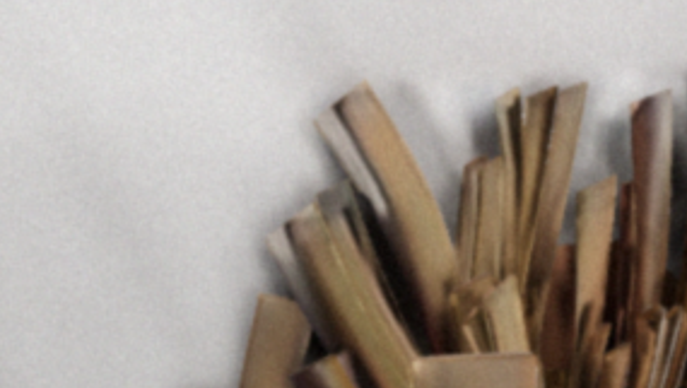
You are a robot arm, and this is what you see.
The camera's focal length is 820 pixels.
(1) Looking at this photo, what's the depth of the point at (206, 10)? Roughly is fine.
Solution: The depth is 26 centimetres.
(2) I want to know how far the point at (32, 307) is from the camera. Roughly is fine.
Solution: Somewhere near 29 centimetres.
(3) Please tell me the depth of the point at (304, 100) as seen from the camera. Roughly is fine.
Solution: 27 centimetres, roughly.
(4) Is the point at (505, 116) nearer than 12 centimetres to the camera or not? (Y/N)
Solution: N.
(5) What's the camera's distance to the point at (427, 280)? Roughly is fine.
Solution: It's 27 centimetres away.
